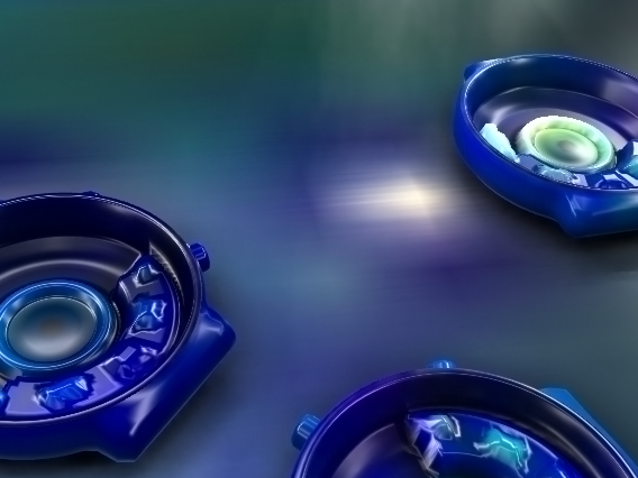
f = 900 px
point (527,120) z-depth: 181 mm
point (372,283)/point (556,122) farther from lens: Point (556,122)
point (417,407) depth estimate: 124 mm
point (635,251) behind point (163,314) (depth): 28 mm
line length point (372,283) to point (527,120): 56 mm
